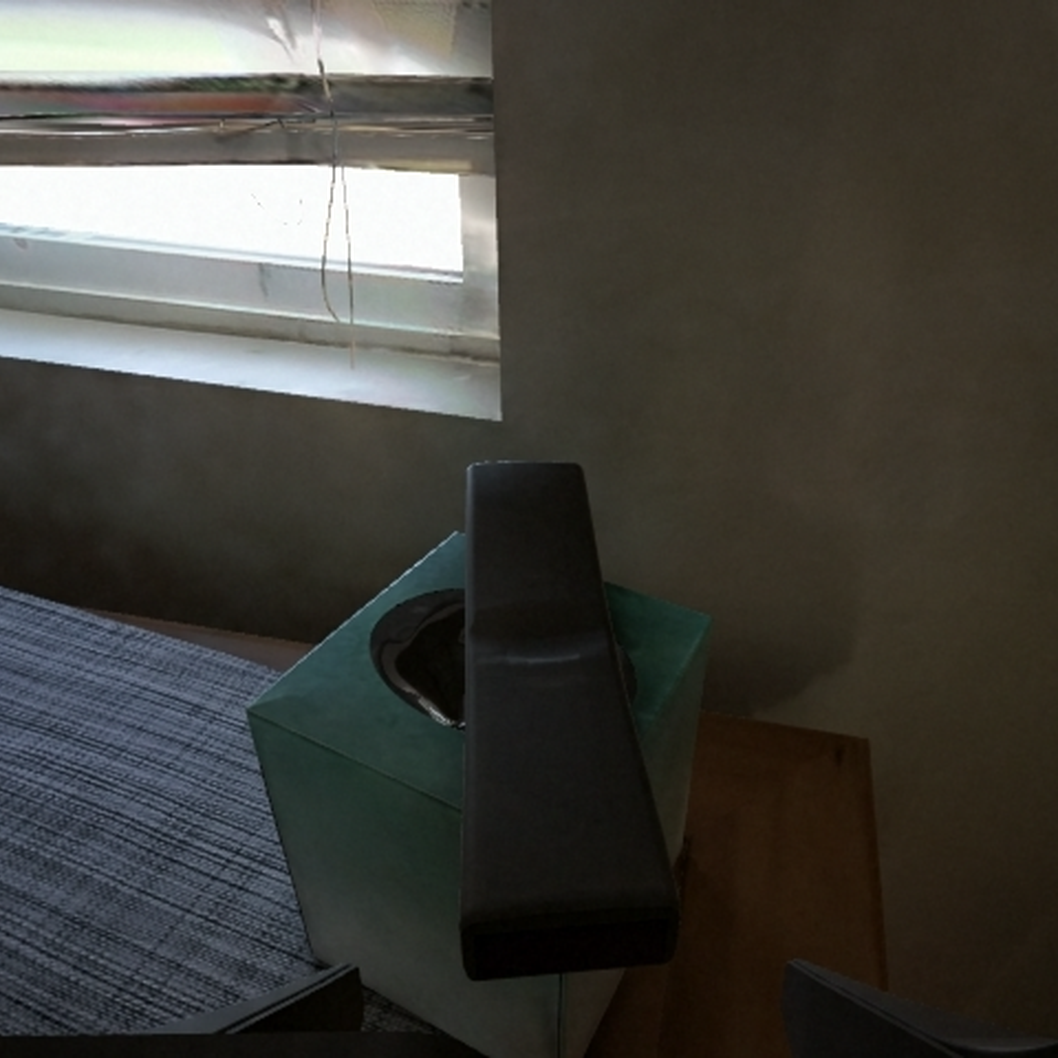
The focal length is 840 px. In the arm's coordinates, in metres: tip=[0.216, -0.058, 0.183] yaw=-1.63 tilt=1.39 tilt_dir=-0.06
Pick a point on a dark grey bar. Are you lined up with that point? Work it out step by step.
Dark grey bar: pixel (583, 854)
Where the gripper would land if it went straight down: below the image
Gap right in the image: about 0.002 m
Gap up in the image: about 0.036 m
Image right, in the arm's axes = (cos(yaw), sin(yaw)) = (cos(-1.63), sin(-1.63)) = (-0.059, -0.998)
Image up, in the arm's axes = (-sin(yaw), cos(yaw)) = (0.998, -0.059)
Move = gap right * image right + gap up * image up = 0.002 * (-0.059, -0.998) + 0.036 * (0.998, -0.059) = (0.036, -0.004) m
New position = tip + move = (0.216, -0.058) + (0.036, -0.004) = (0.252, -0.062) m
Length of the move = sqrt(0.036^2 + (-0.004)^2) = 0.036 m
Lined up (within 0.02 m)? 0.036 >= 0.02, so no
